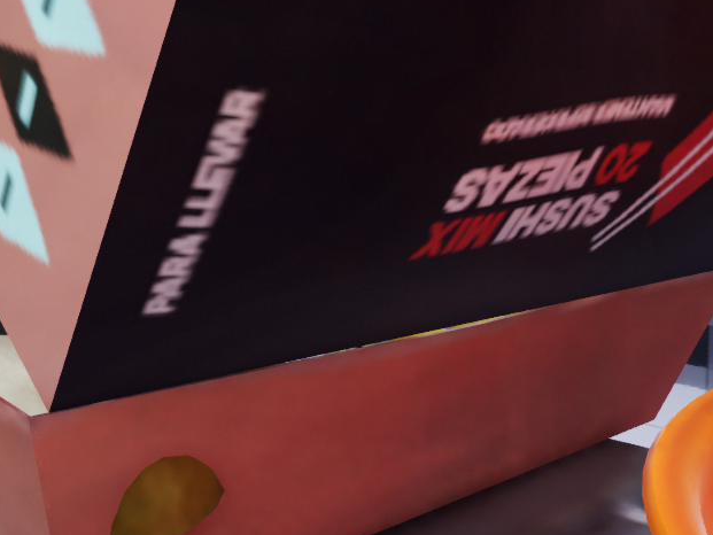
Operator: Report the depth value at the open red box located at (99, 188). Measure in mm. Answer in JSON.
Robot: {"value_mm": 165}
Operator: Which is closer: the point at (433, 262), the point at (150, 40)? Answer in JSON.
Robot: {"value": "point at (150, 40)"}
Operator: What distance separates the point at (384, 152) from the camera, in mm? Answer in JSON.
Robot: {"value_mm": 180}
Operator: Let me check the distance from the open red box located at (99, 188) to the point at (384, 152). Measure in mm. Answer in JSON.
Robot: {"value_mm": 44}
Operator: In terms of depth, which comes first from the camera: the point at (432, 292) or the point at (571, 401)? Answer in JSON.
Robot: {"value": "point at (432, 292)"}
